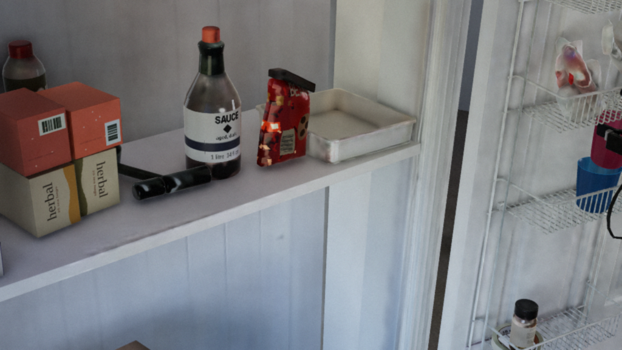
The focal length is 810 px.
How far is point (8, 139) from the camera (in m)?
1.033
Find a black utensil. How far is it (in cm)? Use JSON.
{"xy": [155, 183], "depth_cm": 116.9}
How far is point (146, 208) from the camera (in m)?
1.153
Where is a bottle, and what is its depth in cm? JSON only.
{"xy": [219, 117], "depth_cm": 119.2}
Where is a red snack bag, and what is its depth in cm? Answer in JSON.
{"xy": [287, 118], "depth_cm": 124.6}
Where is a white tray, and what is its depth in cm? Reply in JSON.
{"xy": [348, 128], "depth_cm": 141.2}
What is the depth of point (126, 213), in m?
1.140
